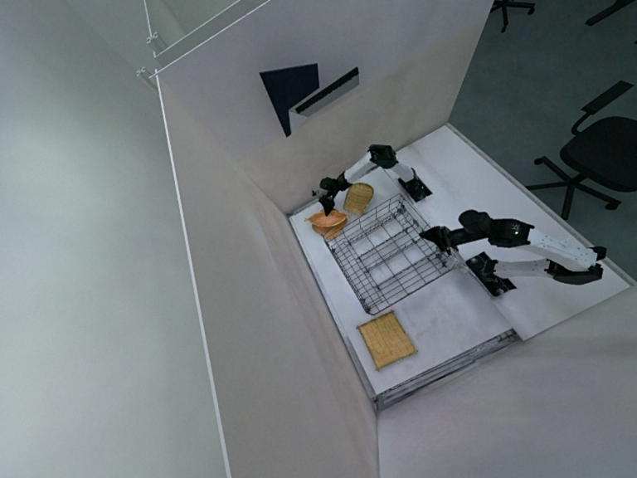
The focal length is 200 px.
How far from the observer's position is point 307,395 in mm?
458

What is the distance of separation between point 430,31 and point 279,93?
659mm

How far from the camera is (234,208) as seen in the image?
621 mm

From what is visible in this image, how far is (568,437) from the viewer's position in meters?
0.443

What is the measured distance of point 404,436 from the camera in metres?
0.722

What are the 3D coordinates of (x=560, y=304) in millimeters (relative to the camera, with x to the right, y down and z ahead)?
(1078, 294, 889)

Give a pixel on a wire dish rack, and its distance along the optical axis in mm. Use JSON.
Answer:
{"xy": [401, 206], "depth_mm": 1137}

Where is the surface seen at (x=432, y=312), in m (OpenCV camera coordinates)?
(0.574, 0.370, 1.004)

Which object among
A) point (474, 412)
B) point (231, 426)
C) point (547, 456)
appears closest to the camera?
point (231, 426)

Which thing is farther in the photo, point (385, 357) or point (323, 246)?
point (323, 246)

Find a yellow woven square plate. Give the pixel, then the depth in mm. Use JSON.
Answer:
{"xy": [391, 346], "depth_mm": 994}

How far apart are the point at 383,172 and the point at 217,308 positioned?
129.4 centimetres

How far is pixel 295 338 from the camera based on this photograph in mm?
556

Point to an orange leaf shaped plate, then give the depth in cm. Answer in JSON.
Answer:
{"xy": [318, 221], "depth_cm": 126.7}

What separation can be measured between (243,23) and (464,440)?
136.2cm

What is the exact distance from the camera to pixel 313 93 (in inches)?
32.16

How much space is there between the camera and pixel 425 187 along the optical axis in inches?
48.51

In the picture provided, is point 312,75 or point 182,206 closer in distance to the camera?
point 182,206

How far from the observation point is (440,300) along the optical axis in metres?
1.011

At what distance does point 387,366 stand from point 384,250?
591 mm
